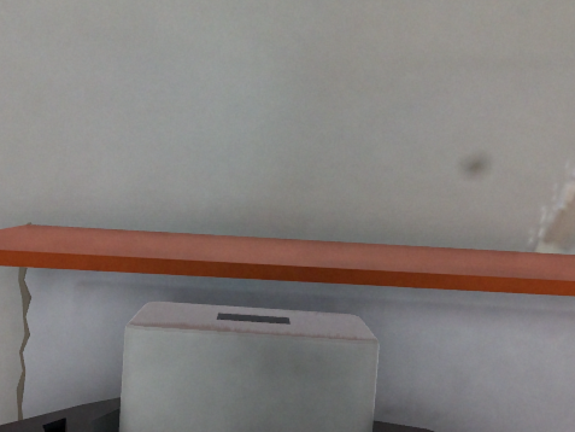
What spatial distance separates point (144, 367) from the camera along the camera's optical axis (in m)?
0.100

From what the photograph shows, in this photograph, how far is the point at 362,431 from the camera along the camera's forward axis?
4.02 inches

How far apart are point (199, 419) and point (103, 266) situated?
30mm

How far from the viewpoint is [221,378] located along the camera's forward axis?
0.100m

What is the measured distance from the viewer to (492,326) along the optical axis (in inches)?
5.55

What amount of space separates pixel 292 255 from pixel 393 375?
50 mm

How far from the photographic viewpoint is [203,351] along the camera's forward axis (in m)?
0.100

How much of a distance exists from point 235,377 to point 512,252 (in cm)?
6.8

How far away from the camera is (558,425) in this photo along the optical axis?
14.3cm

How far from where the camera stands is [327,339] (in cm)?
10.1

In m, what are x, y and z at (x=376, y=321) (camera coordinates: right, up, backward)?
(0.019, -0.023, -0.140)

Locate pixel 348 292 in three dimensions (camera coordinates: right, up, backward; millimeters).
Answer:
(13, -17, -139)

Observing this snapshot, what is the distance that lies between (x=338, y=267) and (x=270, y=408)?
0.026 meters

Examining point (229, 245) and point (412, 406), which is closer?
point (229, 245)

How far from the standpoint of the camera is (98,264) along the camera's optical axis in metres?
0.091

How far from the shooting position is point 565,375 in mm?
142

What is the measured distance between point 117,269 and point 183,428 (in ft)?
0.094

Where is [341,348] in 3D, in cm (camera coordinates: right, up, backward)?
(0.9, -2.1, -10.1)

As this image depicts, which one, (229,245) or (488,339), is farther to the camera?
(488,339)

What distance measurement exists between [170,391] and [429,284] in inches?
1.71

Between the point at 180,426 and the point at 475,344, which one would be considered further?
the point at 475,344
